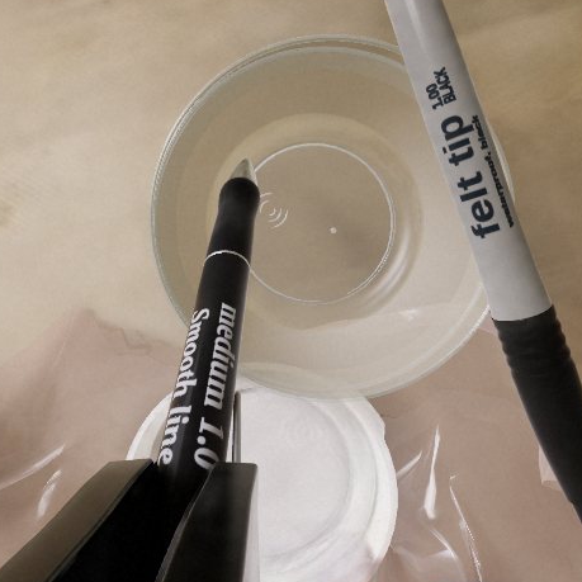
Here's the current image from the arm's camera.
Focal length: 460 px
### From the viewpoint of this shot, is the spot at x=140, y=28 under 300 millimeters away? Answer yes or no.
yes

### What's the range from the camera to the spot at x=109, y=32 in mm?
165

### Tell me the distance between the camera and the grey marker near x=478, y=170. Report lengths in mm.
95

